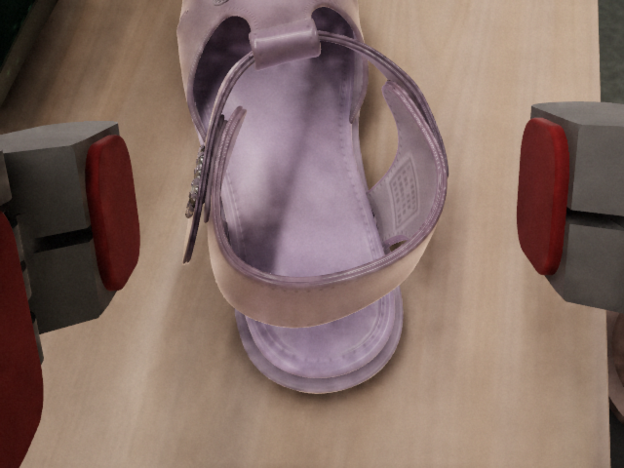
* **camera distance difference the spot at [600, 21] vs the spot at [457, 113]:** 33.6 inches
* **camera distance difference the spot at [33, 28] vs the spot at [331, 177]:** 1.8 inches
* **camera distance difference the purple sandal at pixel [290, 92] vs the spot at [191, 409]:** 1.3 inches
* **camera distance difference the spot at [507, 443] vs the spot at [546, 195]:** 2.4 inches
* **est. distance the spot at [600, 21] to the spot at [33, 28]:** 43.4 inches
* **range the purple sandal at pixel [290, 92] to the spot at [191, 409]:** 4.6 inches
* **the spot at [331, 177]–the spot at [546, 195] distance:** 3.7 inches
